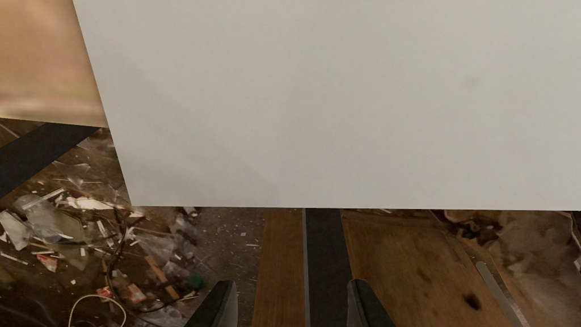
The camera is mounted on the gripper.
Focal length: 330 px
How far off is the spot at pixel 385,72 from whoever took this picture (inches)? Round it.
3 inches
How far off is the spot at pixel 472,141 from whoever took this picture (inches)? Round it.
4 inches
How far off is the spot at pixel 290,171 from whoever took this picture (inches)? Round it.
4 inches
How far off is the spot at pixel 554,0 from whoever took this picture (inches)? Round it.
3 inches
How far off is the spot at pixel 563,164 from whoever took this picture (inches)? Round it.
4 inches
